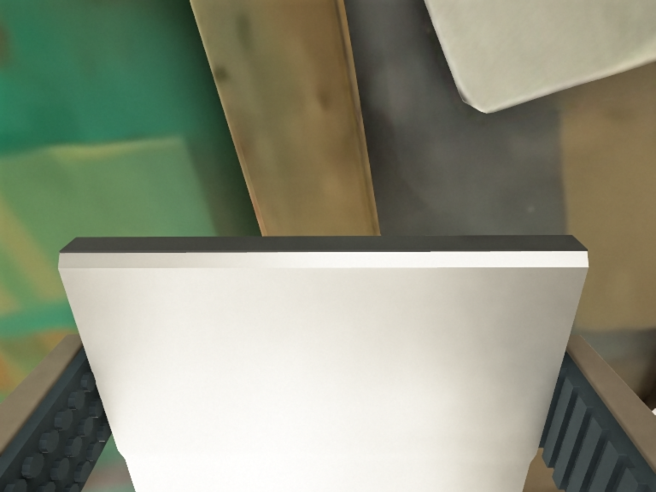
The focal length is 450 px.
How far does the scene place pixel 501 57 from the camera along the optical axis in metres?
0.12

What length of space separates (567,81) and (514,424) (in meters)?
0.08

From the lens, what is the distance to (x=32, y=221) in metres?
0.15

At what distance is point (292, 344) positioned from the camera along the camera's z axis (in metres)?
0.07

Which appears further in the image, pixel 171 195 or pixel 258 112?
pixel 171 195

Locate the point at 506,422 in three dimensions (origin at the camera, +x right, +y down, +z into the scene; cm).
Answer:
(3.2, 3.1, 8.1)

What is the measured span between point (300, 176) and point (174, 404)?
67mm

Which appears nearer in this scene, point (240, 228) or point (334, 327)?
point (334, 327)

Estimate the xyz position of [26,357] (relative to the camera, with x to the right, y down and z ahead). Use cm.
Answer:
(-12.1, 4.5, 18.2)

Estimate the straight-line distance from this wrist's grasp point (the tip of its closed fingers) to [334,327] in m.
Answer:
0.03

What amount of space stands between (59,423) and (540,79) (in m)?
0.13

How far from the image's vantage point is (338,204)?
0.13 m

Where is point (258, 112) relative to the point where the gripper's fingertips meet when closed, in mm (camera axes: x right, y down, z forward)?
(-17, -53, 17)

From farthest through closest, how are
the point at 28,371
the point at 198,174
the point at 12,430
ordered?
the point at 28,371, the point at 198,174, the point at 12,430

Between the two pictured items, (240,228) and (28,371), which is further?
(28,371)

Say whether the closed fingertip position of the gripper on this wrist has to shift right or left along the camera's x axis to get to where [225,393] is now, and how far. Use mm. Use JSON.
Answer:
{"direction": "left", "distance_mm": 17}

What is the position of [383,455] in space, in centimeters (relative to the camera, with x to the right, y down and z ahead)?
(1.1, 4.0, 8.6)

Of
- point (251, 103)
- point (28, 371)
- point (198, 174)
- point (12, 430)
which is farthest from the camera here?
point (28, 371)

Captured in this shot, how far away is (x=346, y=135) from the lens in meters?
0.12

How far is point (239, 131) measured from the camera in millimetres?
119

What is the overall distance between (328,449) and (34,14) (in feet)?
0.45

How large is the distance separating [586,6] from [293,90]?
6.7cm

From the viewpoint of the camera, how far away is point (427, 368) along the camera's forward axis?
2.97 inches

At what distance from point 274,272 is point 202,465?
0.05 metres

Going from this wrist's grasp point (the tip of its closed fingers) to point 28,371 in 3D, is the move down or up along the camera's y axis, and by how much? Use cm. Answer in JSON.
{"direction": "down", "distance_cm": 3.2}

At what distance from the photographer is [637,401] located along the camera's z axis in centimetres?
6.7

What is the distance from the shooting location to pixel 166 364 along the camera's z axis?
3.01 inches
